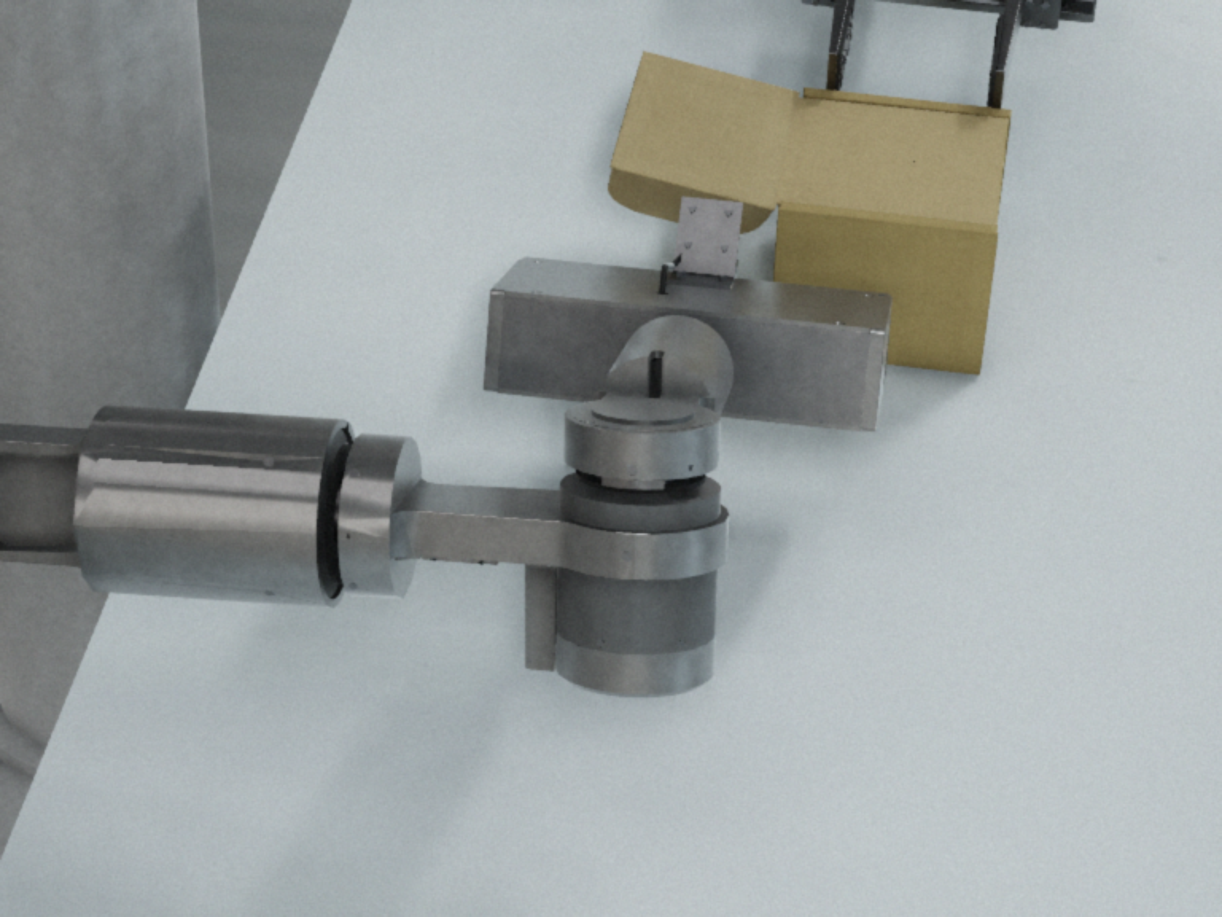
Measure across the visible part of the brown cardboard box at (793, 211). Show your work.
Physical span ≈ 17.9 cm
Edge pixels: (609, 182), (997, 244)
Span in pixels = sqrt((997 - 609)^2 + (244 - 182)^2) = 393 px
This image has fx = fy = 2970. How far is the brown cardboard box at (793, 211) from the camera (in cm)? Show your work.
Depth = focal length * physical span / span in pixels = 2970 * 17.9 / 393 = 135.3 cm
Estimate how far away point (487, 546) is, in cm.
109.0
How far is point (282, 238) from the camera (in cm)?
146.5
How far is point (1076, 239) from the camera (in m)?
1.480
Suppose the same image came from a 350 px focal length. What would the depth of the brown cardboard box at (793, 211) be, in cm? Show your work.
Depth = focal length * physical span / span in pixels = 350 * 17.9 / 393 = 15.9 cm
